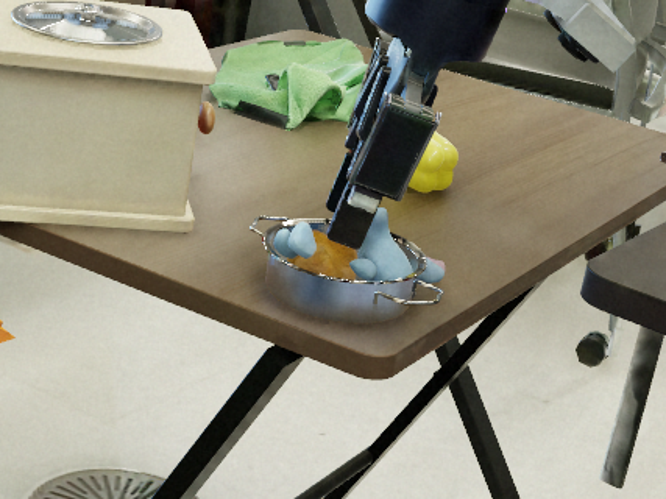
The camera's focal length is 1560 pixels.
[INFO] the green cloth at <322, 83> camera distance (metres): 1.257
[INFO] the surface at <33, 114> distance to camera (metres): 0.957
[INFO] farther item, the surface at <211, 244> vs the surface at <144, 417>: surface at <144, 417>
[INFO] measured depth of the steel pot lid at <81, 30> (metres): 0.988
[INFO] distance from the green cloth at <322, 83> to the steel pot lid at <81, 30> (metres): 0.308
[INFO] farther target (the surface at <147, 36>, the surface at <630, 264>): surface at <147, 36>
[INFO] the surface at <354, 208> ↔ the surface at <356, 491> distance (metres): 1.291
